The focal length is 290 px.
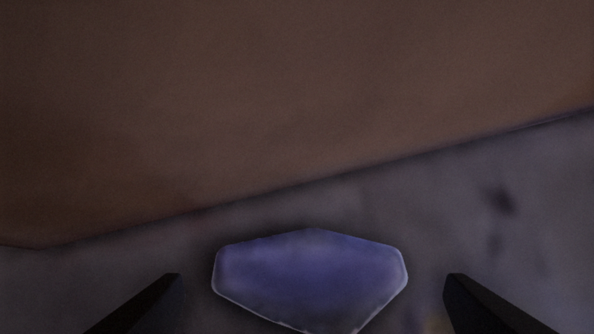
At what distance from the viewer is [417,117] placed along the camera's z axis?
0.287 ft

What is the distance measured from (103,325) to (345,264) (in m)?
0.068

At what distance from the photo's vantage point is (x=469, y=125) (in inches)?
4.19

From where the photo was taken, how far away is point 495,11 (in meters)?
0.054

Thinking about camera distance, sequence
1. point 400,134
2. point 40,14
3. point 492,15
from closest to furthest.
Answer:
1. point 40,14
2. point 492,15
3. point 400,134

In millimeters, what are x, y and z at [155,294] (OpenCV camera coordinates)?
(-36, 32, 74)

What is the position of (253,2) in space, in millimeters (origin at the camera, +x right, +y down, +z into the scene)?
(-6, -22, 40)

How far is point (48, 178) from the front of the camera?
0.215 feet

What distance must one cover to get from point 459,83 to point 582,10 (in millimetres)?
25

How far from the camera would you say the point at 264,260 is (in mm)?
98

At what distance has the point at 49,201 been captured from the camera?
2.98 inches

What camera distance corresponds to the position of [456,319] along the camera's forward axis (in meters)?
0.080

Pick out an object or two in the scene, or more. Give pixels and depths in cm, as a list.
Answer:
- small scrap [339,279]: 9.7 cm

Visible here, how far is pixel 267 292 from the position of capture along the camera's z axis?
96mm

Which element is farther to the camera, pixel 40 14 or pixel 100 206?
pixel 100 206

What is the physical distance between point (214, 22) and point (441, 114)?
75 mm

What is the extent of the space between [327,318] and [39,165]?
87 mm

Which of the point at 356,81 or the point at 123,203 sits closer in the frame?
the point at 356,81
